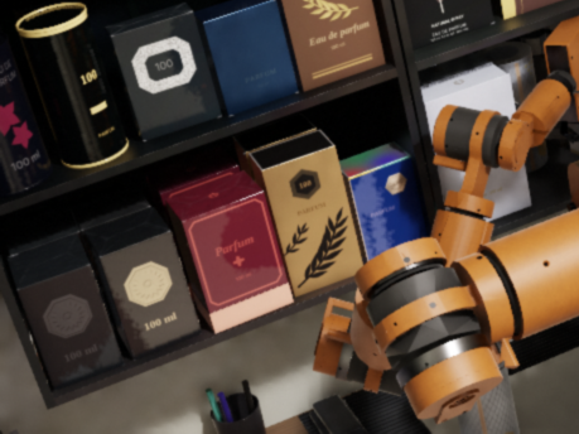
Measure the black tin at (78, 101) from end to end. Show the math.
Actual size ≈ 19.8 cm
Edges: (47, 6), (100, 165)
Apparent size = √((100 − 47)² + (165 − 6)²) = 168 px
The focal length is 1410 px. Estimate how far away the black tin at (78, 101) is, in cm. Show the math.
Depth = focal length × actual size / apparent size = 1410 × 19.8 / 168 = 166.2 cm
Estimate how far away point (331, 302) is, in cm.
170.8
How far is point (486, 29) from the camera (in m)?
1.850
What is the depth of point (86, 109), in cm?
166.4
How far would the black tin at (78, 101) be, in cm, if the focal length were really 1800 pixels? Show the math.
Depth = focal length × actual size / apparent size = 1800 × 19.8 / 168 = 212.1 cm
